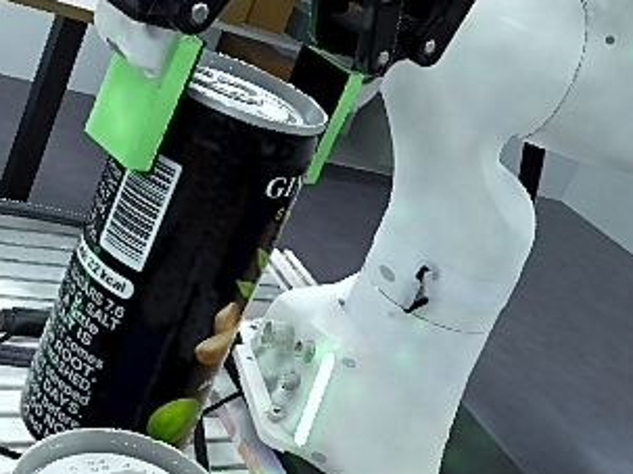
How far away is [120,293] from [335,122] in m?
0.077

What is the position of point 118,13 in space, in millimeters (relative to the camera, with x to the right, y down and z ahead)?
(-45, -51, 213)

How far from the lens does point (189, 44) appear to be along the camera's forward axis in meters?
0.219

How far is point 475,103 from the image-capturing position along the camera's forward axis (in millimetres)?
598

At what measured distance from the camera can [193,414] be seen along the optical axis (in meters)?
0.276

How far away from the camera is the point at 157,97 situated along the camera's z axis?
0.222 metres

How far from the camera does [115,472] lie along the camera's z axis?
0.724ft

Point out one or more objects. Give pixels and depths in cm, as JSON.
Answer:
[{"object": "black beverage can", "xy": [159, 237], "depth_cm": 24.1}]

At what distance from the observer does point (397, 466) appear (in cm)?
70.8

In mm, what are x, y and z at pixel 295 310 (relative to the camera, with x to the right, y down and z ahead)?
(-17, 59, 768)

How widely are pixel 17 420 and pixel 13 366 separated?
0.186ft

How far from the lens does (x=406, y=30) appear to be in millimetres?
272

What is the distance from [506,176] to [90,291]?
45.4cm

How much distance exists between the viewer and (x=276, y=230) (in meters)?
0.256
